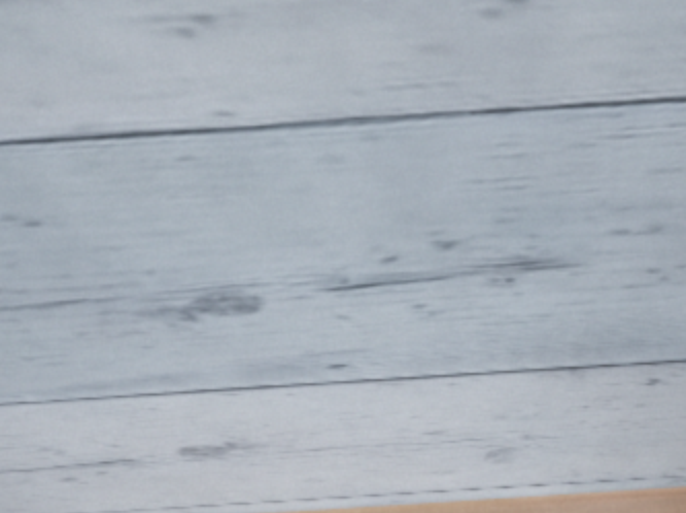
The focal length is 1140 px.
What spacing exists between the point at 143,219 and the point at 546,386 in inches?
4.43

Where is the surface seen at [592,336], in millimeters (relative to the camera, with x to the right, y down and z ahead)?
(50, 16, 223)

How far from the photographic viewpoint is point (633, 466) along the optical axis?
31.8 centimetres

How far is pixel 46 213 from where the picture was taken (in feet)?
0.565

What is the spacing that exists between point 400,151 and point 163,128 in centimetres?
3.2

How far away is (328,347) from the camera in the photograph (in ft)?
0.738

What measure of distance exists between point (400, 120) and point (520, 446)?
0.538 ft

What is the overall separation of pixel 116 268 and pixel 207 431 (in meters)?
0.093

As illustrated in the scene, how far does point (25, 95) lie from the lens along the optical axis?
0.473 feet

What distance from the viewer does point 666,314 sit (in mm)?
213

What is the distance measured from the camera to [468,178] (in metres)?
0.164

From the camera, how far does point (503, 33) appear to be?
0.436 feet

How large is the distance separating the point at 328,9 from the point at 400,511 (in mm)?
246

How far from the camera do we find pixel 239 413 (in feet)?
0.859

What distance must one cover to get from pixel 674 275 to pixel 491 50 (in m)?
0.078

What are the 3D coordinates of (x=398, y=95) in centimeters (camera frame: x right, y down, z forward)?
(0.7, -2.0, 14.5)

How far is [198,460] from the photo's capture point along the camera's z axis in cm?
29.7

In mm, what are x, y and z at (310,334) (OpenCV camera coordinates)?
(-6, 15, 219)
